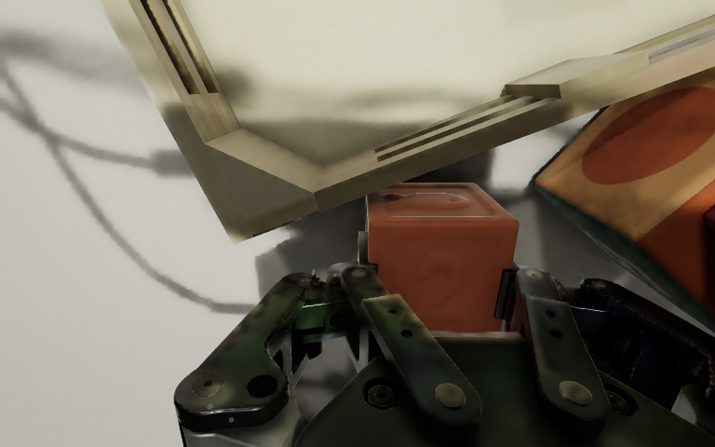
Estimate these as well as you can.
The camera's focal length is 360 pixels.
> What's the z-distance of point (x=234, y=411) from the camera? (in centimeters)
7.2 cm.
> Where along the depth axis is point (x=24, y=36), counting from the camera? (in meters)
0.165 m.
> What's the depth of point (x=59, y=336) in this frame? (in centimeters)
22.4 cm.
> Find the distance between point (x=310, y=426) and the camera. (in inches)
2.8 in.
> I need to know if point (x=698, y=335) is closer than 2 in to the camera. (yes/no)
No.
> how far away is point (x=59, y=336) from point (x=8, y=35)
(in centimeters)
16.8 cm.
